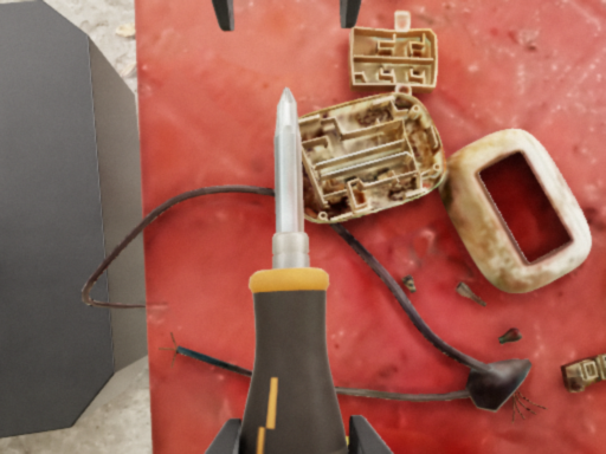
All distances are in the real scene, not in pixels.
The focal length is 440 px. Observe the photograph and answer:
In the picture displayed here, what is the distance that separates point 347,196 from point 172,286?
0.336ft

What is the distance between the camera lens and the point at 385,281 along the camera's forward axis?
9.03 inches

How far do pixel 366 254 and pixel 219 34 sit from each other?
14.6 cm

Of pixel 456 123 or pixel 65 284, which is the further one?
pixel 65 284

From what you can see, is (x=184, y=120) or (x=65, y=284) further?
(x=65, y=284)

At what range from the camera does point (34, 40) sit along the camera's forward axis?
635mm

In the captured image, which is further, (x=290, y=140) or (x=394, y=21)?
(x=394, y=21)

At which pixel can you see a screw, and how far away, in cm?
(462,290), 22.8 cm

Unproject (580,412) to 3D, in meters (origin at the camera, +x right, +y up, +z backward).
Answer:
(0.145, -0.097, -0.230)

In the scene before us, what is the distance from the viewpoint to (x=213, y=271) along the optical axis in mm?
229

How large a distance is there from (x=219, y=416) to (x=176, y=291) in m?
0.07

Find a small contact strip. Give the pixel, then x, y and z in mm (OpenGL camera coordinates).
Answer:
[578, 380], at (141, -79, -226)

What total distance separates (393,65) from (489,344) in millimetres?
161

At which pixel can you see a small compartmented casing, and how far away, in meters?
(388, 69), 0.246 meters

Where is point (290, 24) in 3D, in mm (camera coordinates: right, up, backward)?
(-7, 115, -248)

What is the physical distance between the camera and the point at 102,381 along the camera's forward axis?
582mm

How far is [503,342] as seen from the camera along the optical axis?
8.97 inches

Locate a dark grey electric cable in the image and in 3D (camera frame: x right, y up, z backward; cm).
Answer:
(492, 391), at (9.5, -8.3, -22.0)

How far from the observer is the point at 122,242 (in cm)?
22.6

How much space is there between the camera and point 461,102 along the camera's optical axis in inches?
9.75

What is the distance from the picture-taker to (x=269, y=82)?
0.24 metres
